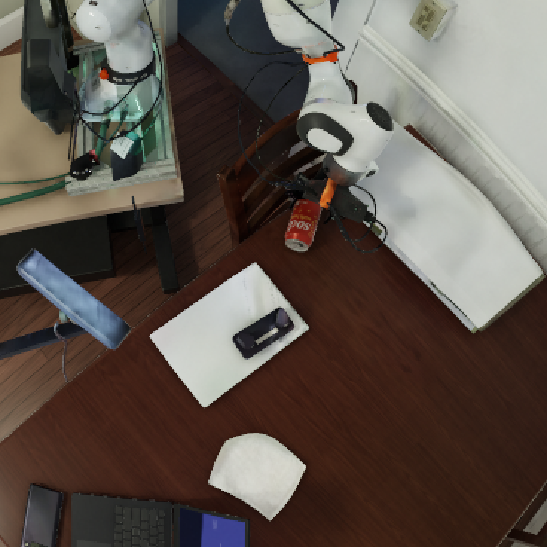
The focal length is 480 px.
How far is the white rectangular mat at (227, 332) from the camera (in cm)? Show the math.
Real size: about 29.7 cm
Endpoints: (175, 372), (280, 293)
Size in the image = sqrt((280 - 175)^2 + (372 - 293)^2) = 131 px
Distance from the camera = focal length * real size / size in the image = 480 * 29.7 / 131 = 108.8 cm
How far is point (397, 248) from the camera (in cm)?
117.4
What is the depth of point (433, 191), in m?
1.109
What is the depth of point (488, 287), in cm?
110.4
